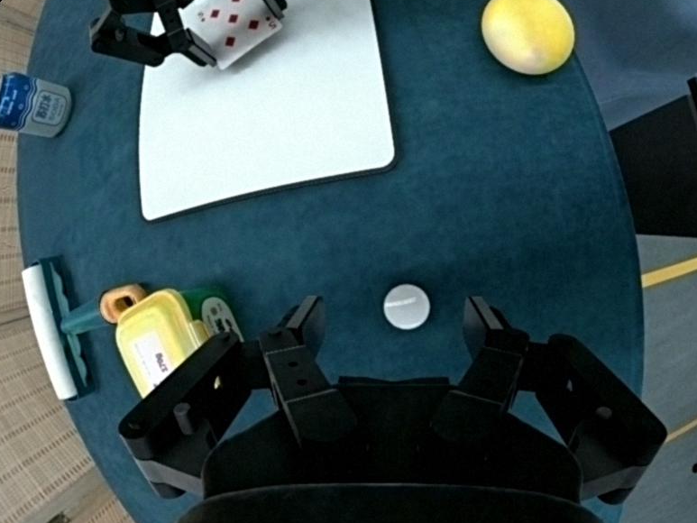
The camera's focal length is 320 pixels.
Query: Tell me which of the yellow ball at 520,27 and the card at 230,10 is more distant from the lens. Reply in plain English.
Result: Depth comparison of the yellow ball at 520,27 and the card at 230,10: the farther is the card.
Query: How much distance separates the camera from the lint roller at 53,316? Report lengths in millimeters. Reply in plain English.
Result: The lint roller at 53,316 is at a depth of 223 millimeters.
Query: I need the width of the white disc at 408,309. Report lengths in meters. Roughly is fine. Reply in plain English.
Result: The real width of the white disc at 408,309 is roughly 0.03 meters.
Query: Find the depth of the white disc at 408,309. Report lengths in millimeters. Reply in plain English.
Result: Looking through the camera, the white disc at 408,309 is about 207 millimeters away.
